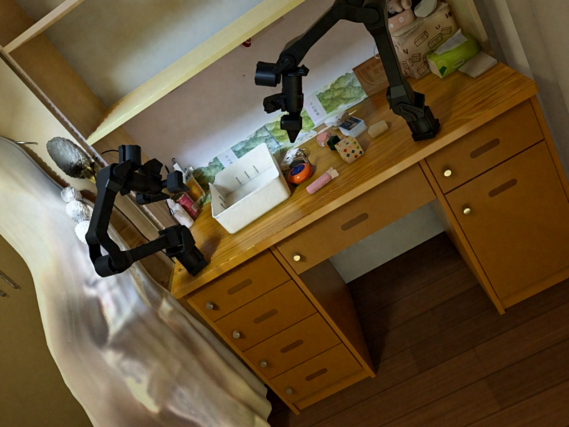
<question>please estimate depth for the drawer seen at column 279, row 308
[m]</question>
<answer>1.70 m, roughly.</answer>
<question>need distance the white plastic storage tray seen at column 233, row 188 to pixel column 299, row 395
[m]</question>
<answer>Around 0.80 m.</answer>
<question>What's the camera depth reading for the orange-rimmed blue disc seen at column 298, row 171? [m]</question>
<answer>1.68 m, roughly.</answer>
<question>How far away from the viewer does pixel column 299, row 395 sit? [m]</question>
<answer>About 1.92 m.</answer>
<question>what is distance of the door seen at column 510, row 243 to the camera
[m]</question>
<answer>The camera is 1.65 m from the door seen at column 510, row 243.</answer>
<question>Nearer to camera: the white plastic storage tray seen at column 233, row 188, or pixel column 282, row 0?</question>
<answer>Pixel column 282, row 0 is the nearer one.</answer>
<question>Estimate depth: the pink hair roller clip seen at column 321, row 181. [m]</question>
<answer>1.58 m.</answer>
